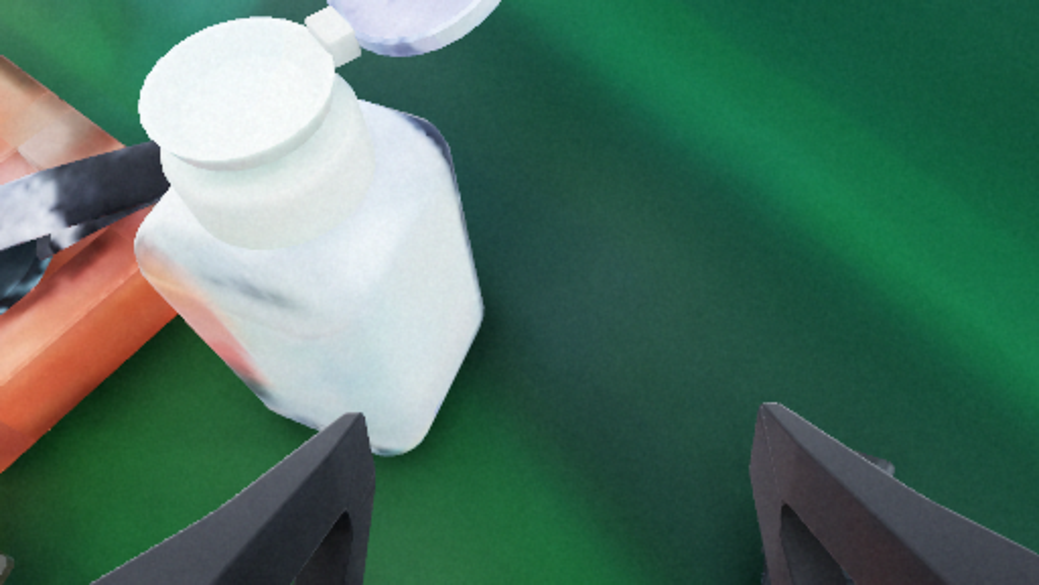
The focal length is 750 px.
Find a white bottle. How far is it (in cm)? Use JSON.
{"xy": [325, 309], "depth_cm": 15.1}
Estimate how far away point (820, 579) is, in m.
0.10
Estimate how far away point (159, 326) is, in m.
0.25
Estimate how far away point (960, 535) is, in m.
0.07
